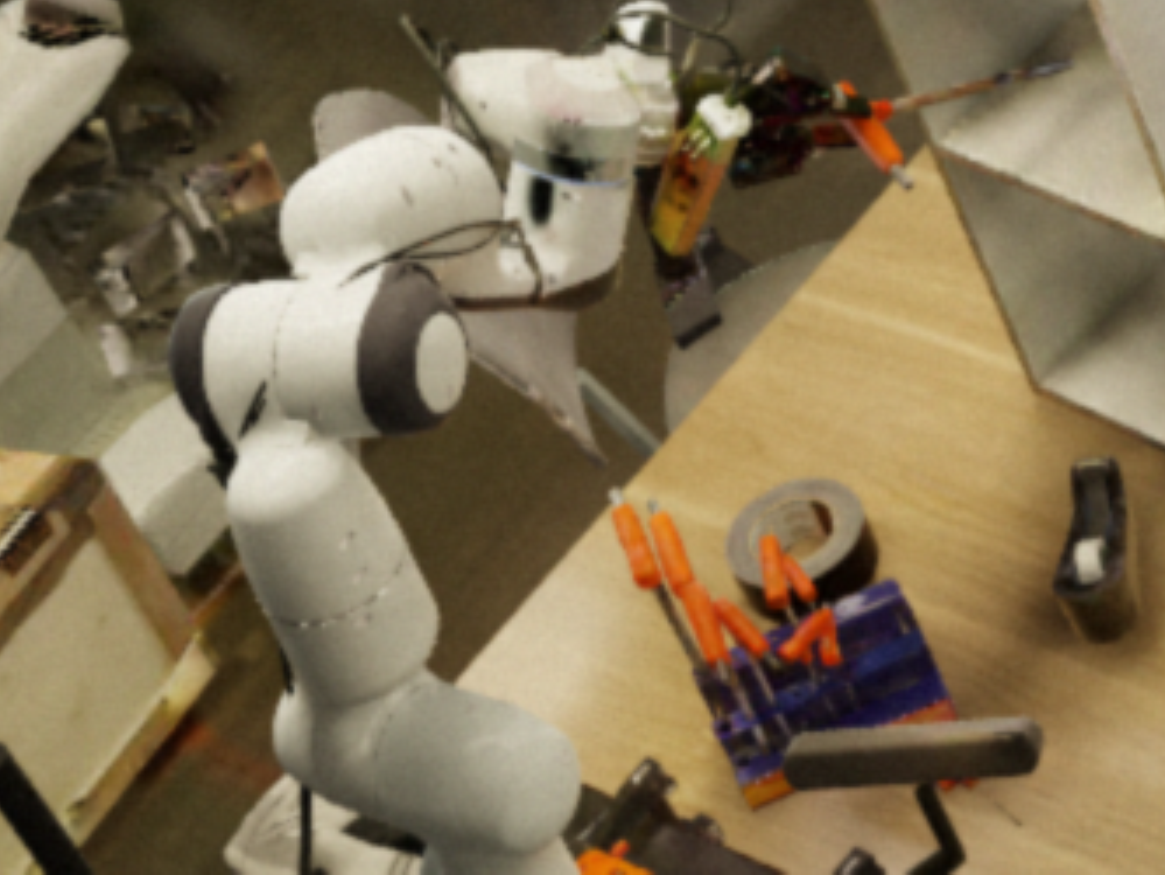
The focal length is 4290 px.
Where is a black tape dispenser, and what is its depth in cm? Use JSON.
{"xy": [1093, 603], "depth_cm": 354.3}
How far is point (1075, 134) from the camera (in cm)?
357.5
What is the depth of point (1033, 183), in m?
3.550
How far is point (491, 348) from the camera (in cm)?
393.3
